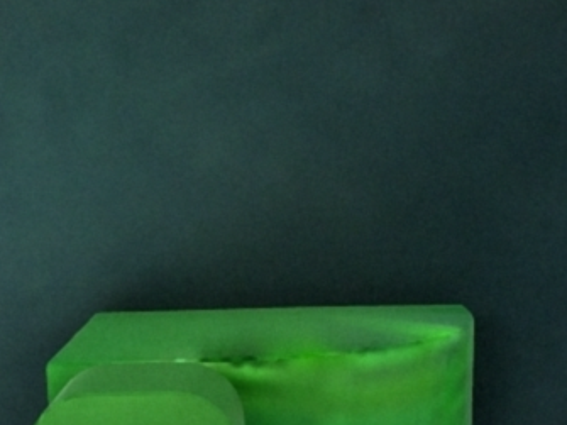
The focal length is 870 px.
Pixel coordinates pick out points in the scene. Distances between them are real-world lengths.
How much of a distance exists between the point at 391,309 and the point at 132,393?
0.190 feet

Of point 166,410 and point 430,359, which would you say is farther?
point 430,359

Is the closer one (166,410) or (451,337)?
(166,410)

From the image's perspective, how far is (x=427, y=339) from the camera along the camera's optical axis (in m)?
0.128

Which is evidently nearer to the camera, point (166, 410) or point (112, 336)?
point (166, 410)

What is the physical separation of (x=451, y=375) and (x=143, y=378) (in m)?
0.048

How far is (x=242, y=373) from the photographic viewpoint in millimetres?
122

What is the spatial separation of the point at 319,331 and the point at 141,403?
36 mm

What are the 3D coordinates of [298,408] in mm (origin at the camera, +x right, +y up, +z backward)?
(2, -28, -122)

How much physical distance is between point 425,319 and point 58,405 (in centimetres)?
6.2

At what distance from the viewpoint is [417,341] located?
5.00 inches

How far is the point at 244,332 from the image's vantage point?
13.6 cm

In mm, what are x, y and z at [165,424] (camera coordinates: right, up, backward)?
(-15, -27, -108)

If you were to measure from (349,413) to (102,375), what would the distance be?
35 mm

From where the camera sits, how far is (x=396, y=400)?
126 millimetres

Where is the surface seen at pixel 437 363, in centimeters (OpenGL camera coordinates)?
(2.3, -2.3, -13.0)

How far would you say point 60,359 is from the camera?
0.404 feet

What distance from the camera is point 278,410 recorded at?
0.402 feet

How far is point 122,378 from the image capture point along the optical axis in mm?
114

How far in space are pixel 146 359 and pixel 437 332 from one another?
4.4 cm

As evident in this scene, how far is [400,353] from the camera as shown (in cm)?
12.5
